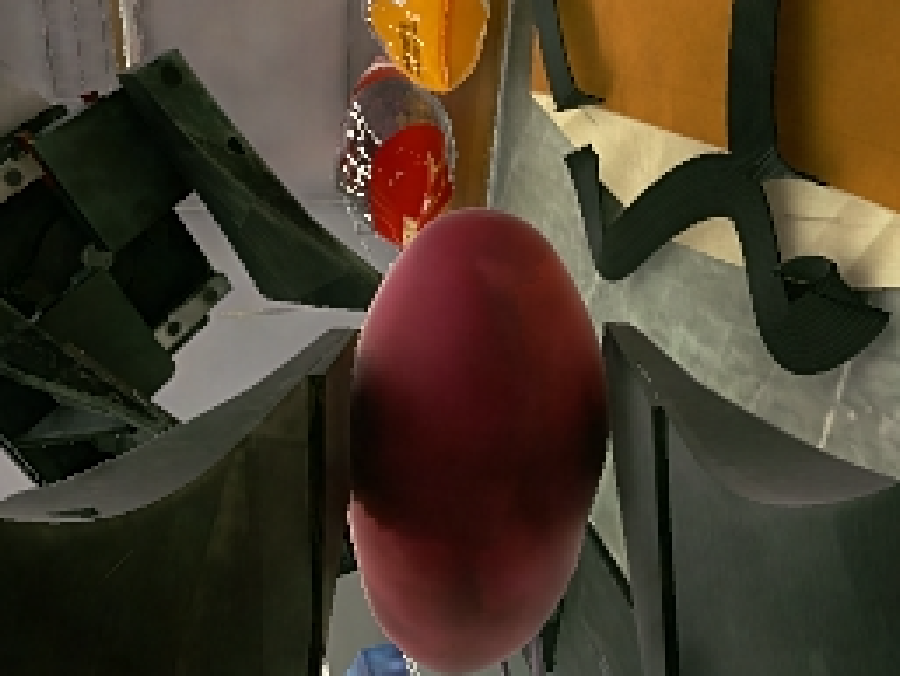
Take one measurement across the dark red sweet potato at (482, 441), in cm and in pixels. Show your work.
Actual size ≈ 4.2 cm
Endpoints: (350, 438), (608, 445)
Size in the image = √((608 - 350)² + (445 - 438)²) = 258 px
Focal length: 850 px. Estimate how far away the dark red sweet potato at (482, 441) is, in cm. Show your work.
Depth = focal length · actual size / size in the image = 850 · 4.2 / 258 = 13.8 cm
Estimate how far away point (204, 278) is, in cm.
34.2
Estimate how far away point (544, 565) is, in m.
0.141
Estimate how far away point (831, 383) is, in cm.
32.0
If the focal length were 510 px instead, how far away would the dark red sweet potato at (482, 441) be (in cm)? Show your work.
Depth = focal length · actual size / size in the image = 510 · 4.2 / 258 = 8.3 cm
